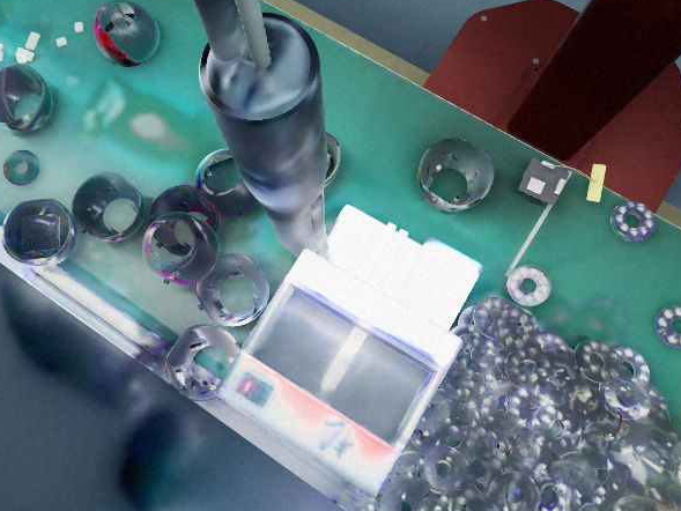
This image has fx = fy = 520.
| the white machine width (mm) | 130 |
